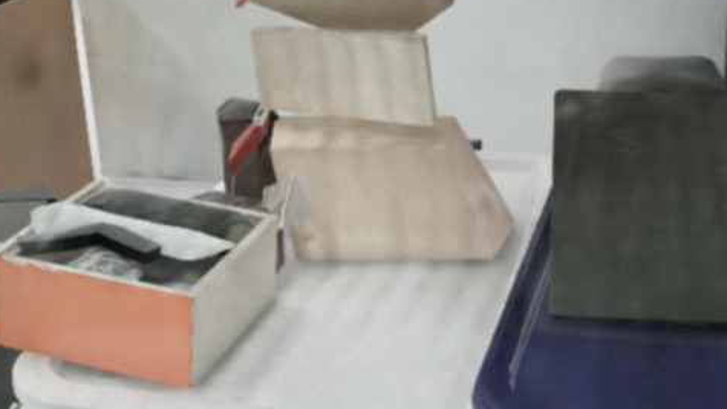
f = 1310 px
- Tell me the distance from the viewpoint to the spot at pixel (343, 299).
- 86.4 centimetres.
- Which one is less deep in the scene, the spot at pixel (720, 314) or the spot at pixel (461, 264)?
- The spot at pixel (720, 314).
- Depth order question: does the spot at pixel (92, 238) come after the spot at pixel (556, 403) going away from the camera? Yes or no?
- Yes.
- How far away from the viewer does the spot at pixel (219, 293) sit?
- 77.0 centimetres.
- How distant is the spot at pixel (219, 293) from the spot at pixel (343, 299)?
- 11.9 centimetres.
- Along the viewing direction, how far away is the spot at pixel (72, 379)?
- 77.3 centimetres.
